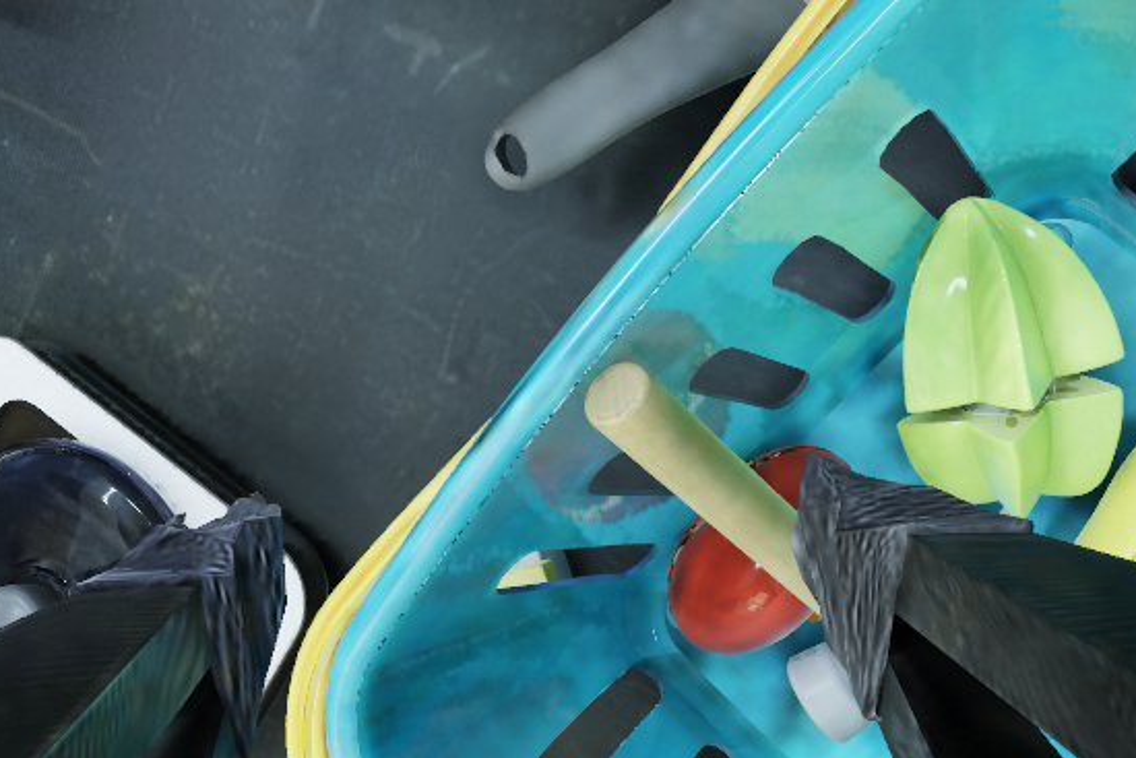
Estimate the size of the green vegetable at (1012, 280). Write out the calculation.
True size ≈ 4.7 cm
Opposite edges: (1011, 206), (1015, 408)
Apparent size = √((1015 - 1011)² + (408 - 206)²) = 202 px
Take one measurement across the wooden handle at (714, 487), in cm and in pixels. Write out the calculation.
True size ≈ 1.5 cm
Opposite edges: (694, 512), (739, 458)
Apparent size = √((739 - 694)² + (512 - 458)²) = 70 px
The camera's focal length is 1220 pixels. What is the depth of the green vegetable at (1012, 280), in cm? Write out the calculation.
Depth = focal length × true size / apparent size = 1220 × 4.7 / 202 = 28.4 cm
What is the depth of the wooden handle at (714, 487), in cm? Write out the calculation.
Depth = focal length × true size / apparent size = 1220 × 1.5 / 70 = 26.1 cm
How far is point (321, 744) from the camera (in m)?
0.272
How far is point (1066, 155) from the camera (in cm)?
29.2
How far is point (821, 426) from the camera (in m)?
0.340
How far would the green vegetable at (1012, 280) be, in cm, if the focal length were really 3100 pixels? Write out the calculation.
Depth = focal length × true size / apparent size = 3100 × 4.7 / 202 = 72.1 cm
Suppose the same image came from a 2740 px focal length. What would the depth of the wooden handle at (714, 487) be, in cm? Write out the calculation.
Depth = focal length × true size / apparent size = 2740 × 1.5 / 70 = 58.7 cm
